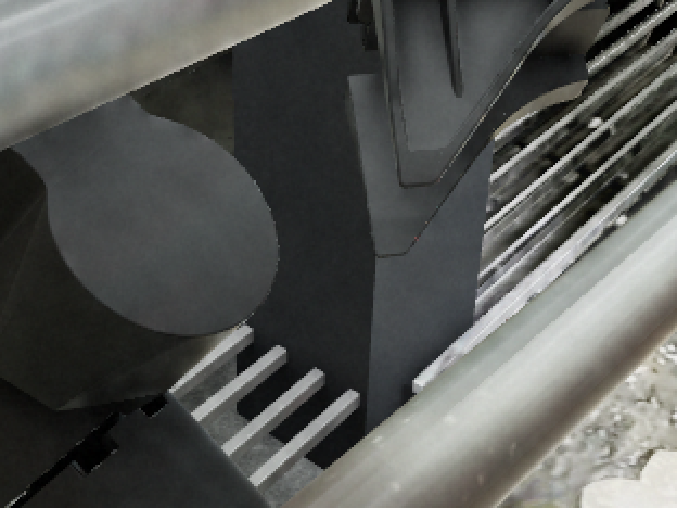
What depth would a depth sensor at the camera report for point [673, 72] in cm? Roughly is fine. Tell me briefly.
The camera is 144 cm from point [673, 72].
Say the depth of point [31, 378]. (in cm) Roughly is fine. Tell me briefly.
Its depth is about 31 cm.
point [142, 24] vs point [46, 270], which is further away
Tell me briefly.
Looks like point [46, 270].
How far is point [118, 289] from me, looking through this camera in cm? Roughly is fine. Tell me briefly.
Maybe 28 cm.
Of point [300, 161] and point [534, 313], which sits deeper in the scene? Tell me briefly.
Point [300, 161] is the more distant one.
